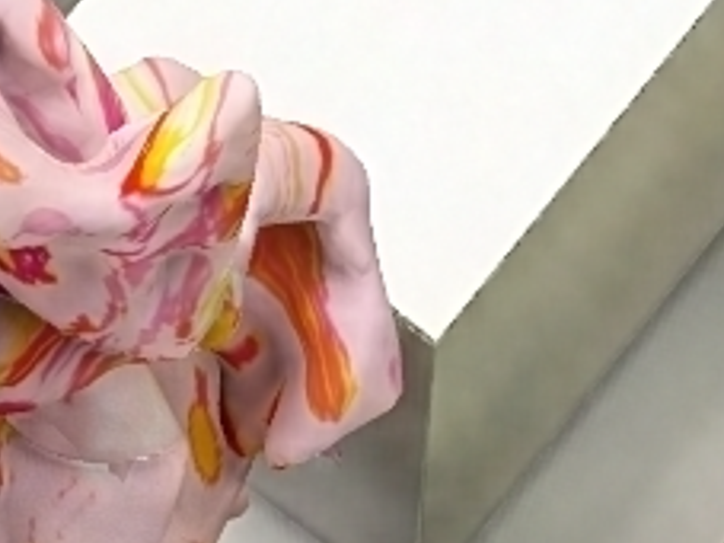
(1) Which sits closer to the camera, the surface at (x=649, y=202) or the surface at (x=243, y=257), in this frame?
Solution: Going with the surface at (x=243, y=257).
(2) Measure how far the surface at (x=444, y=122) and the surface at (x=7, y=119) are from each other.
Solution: Looks like 0.50 meters.
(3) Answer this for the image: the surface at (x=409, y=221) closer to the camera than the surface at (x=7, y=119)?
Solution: no
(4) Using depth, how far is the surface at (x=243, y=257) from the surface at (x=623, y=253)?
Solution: Somewhere around 0.65 meters.
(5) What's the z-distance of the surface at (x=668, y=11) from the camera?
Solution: Close to 3.24 meters.
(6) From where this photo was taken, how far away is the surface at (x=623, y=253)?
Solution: The surface at (x=623, y=253) sits about 3.44 meters away.
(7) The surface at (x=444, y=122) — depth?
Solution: Roughly 3.21 meters from the viewpoint.
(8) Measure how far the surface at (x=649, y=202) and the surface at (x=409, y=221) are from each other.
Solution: ~0.25 meters
